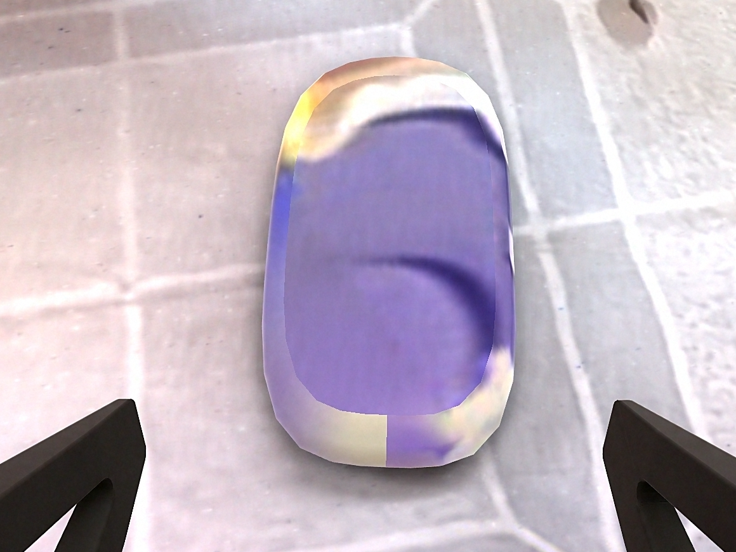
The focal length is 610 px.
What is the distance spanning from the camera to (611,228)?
205 mm

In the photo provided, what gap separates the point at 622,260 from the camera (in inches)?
7.94

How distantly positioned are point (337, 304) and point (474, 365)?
1.60 inches

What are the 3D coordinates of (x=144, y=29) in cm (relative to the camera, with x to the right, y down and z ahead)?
(-8.6, -9.4, 23.4)

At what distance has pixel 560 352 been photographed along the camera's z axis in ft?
0.630

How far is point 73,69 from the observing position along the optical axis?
0.751 feet

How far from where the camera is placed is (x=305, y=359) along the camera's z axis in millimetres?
163

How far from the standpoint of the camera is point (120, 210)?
21.1cm

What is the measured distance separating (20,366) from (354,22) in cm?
17.0

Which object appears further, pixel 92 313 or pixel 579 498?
pixel 92 313

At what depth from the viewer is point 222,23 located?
9.25 inches

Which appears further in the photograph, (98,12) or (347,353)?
(98,12)

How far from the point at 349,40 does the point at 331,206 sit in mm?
88

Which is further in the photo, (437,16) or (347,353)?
(437,16)

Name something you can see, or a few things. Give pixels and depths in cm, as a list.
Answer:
- purple rounded block [406,280]: 17.0 cm

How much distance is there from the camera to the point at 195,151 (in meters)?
0.217

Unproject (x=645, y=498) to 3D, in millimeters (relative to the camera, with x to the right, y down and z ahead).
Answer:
(47, 38, 102)

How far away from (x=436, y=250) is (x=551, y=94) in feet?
0.298
